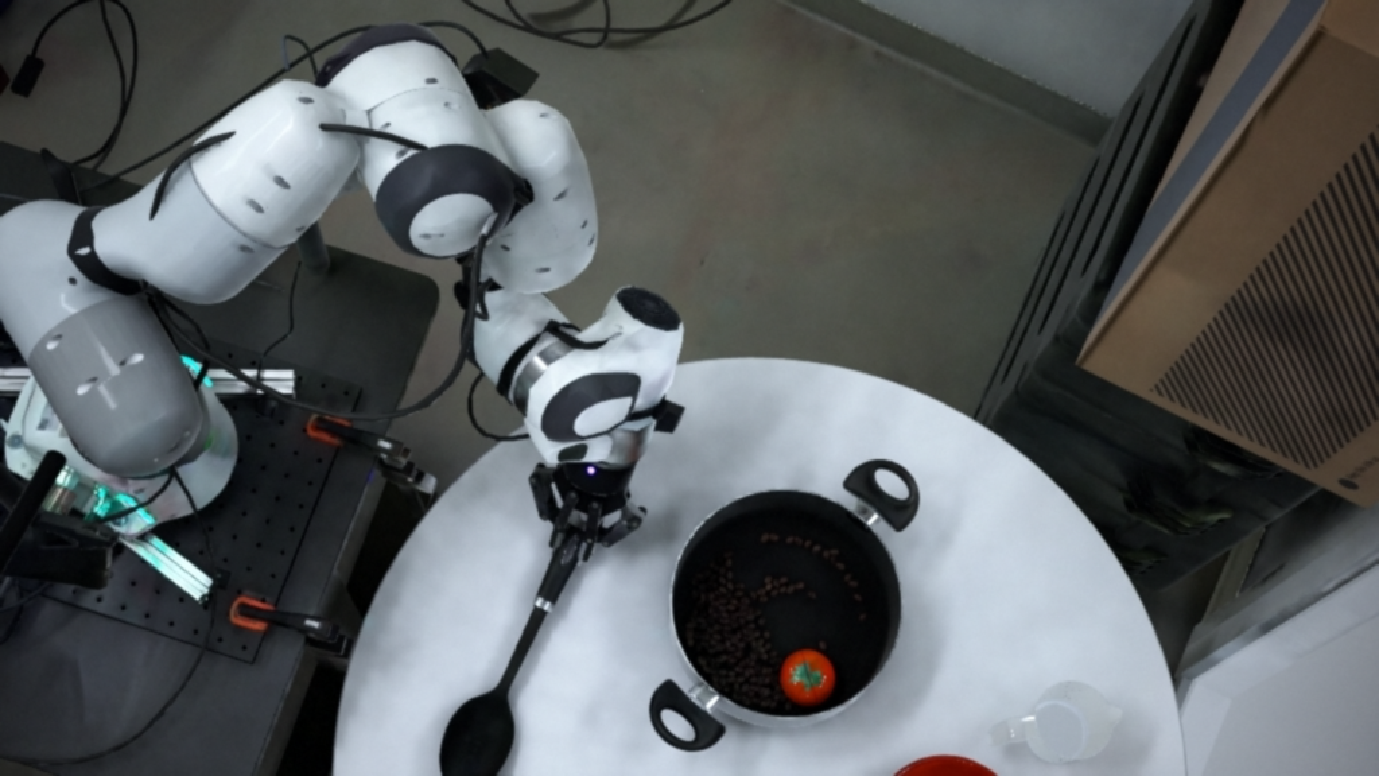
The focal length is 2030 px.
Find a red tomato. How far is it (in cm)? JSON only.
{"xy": [810, 686], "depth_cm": 214.0}
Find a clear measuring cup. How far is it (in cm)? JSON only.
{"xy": [1073, 714], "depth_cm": 219.2}
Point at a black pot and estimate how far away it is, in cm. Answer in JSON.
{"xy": [870, 639], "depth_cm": 219.8}
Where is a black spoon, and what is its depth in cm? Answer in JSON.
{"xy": [472, 738], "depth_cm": 214.2}
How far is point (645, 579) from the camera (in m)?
2.215
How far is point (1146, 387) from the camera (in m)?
2.067
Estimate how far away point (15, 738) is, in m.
1.967
